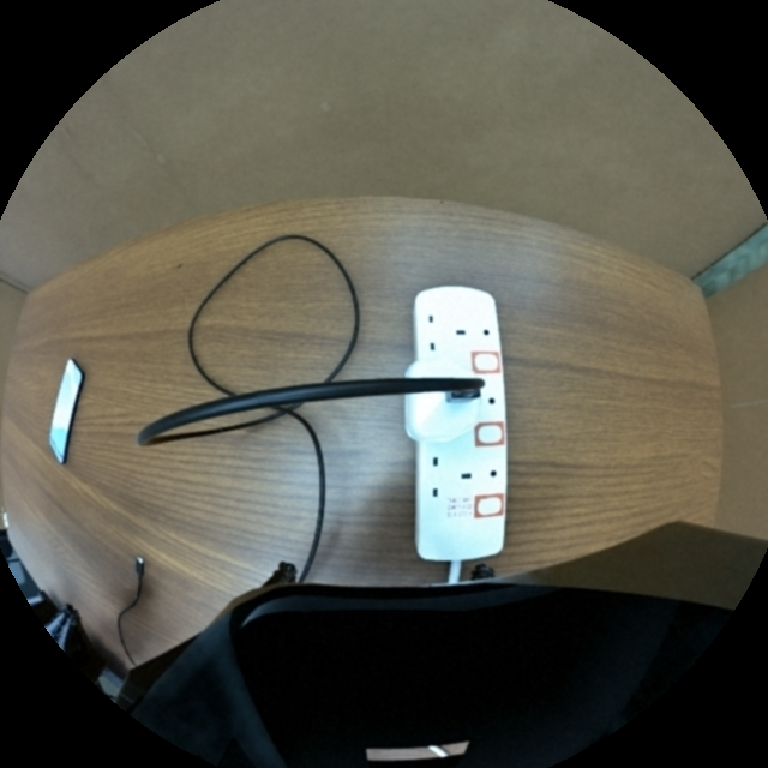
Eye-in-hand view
<question>What is the up/down distance the TCP must travel in the tool frame to align with the spot at pixel <121, 333> (cm)? A rough figure will do.</question>
<answer>up 9cm</answer>
<question>How far are the gripper fingertips from the spot at pixel <202, 394> (cm)? A rough figure will do.</question>
<answer>24cm</answer>
<question>how far the spot at pixel <570, 401> from gripper fingers
In cm, please. A rough figure will do.</question>
<answer>22cm</answer>
<question>Report the distance the spot at pixel <121, 333> lies ahead of the fingertips along the gripper's heading. In cm, please. A rough figure will do.</question>
<answer>20cm</answer>
<question>The spot at pixel <121, 333>, left of the hand or right of it?</question>
<answer>left</answer>
